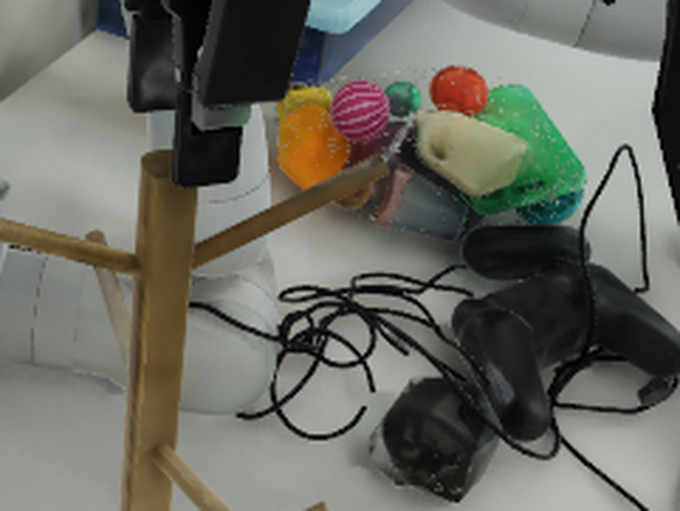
Given 0.4 m, is the point at column 241, row 108 nearer the camera than that?
Options: No | Yes
Answer: No
Tell me the distance from the viewpoint to the point at column 568, row 278.
Options: 1.060 m | 0.645 m
Answer: 1.060 m
Is the point at column 244, row 388 further back in the scene than the point at column 263, row 43?
Options: Yes | No
Answer: Yes
